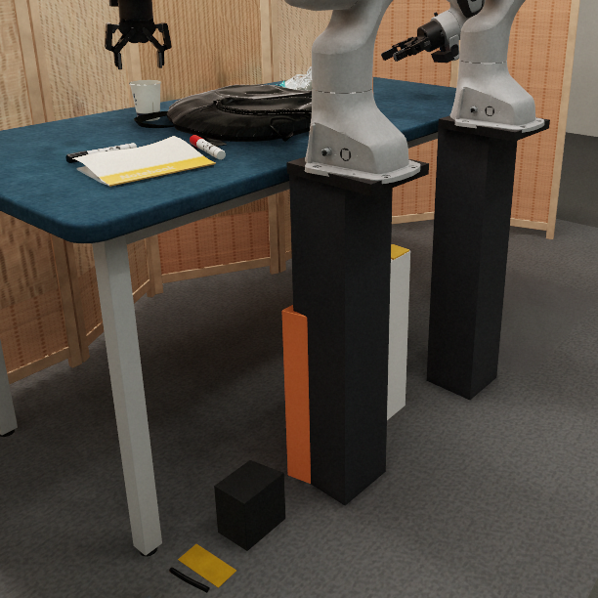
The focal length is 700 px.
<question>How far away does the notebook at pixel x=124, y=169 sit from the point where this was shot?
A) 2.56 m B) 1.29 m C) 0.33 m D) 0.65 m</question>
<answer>B) 1.29 m</answer>
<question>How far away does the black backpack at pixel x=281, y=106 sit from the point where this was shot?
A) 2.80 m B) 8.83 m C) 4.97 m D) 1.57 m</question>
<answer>D) 1.57 m</answer>
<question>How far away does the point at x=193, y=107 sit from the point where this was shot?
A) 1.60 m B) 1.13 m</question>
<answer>A) 1.60 m</answer>
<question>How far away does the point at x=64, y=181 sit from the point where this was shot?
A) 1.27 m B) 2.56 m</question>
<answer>A) 1.27 m</answer>
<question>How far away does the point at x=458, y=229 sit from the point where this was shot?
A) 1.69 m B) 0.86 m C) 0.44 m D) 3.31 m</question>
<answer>A) 1.69 m</answer>
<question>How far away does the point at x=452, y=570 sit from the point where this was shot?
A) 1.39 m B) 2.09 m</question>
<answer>A) 1.39 m</answer>
